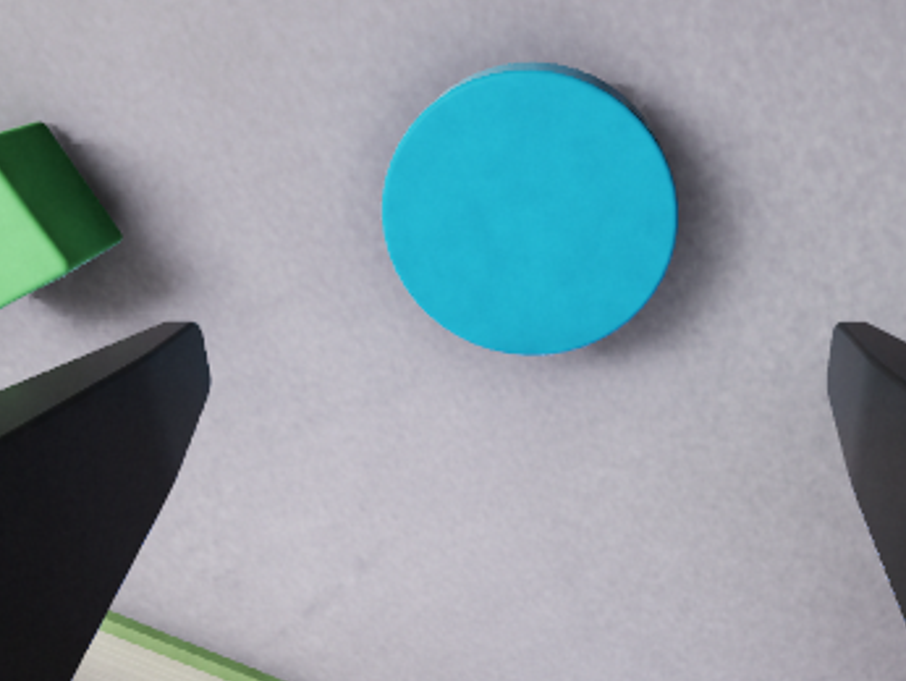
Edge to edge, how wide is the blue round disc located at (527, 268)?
around 0.05 m
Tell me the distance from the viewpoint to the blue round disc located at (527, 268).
around 0.16 m
